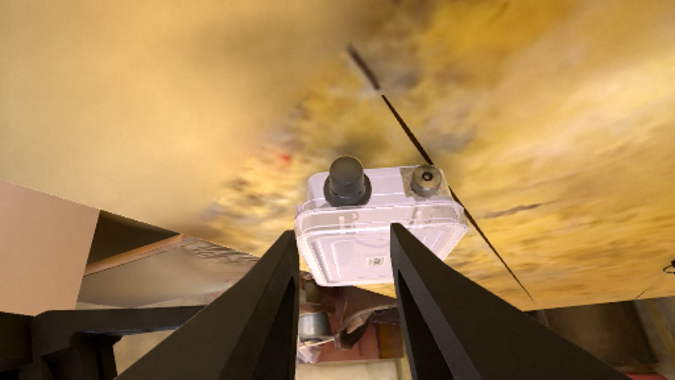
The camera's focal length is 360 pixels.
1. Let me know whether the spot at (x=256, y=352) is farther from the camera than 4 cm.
Yes
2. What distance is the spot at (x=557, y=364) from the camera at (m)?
About 0.049 m
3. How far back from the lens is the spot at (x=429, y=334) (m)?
About 0.097 m
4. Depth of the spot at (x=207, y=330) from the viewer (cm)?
About 6.3 cm
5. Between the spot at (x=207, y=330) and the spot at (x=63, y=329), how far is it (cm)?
About 15.0 cm
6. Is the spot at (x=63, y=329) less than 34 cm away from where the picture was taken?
Yes
